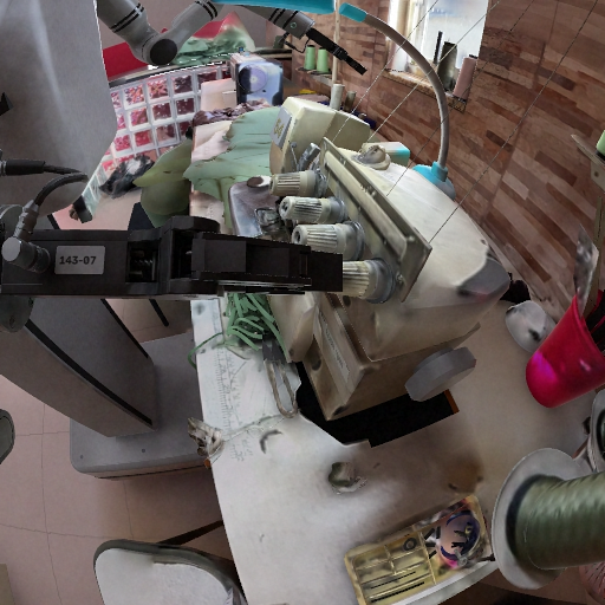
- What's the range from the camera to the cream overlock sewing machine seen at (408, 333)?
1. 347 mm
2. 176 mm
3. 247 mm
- 2
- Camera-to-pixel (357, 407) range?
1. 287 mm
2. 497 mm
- 1
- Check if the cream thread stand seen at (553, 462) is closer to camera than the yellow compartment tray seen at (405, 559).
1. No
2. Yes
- 2
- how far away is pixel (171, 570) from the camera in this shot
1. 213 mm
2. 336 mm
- 1
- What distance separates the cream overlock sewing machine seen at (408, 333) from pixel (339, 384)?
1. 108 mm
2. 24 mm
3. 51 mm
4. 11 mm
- 1
